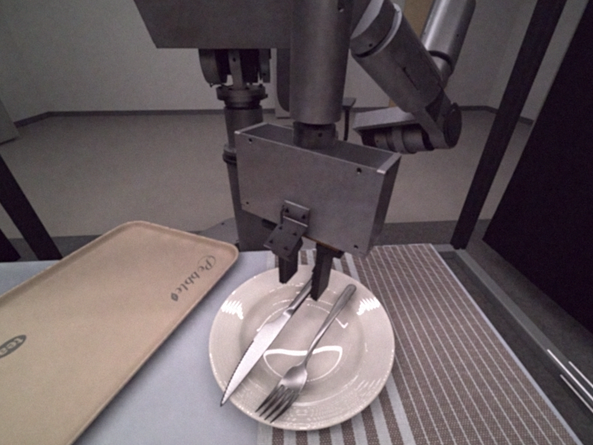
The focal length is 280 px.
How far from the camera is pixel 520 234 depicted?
1224 mm

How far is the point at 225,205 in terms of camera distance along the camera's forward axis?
6.577ft

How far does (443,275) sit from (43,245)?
1.628 metres

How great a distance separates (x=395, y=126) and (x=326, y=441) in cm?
38.3

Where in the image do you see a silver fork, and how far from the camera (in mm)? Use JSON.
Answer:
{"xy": [298, 375], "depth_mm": 282}

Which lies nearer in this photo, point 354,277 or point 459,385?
point 459,385

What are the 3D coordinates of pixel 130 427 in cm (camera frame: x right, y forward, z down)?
(-16.3, 27.8, 20.1)

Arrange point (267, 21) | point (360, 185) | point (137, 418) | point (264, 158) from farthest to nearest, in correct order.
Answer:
point (267, 21), point (137, 418), point (264, 158), point (360, 185)

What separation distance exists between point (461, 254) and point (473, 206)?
27.0 centimetres

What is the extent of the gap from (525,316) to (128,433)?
4.504 feet

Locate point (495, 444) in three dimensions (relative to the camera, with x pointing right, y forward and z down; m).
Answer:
(0.187, 0.256, 0.208)

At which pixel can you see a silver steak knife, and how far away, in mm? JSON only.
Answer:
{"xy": [248, 361], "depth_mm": 288}

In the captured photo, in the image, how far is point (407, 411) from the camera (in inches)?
11.06

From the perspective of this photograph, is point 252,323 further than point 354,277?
No

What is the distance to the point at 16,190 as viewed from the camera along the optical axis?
118.1cm

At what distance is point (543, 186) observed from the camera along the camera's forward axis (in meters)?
1.110

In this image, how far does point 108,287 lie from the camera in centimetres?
43.1

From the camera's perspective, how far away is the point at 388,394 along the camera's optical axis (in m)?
0.294

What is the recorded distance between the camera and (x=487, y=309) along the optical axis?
3.919 ft
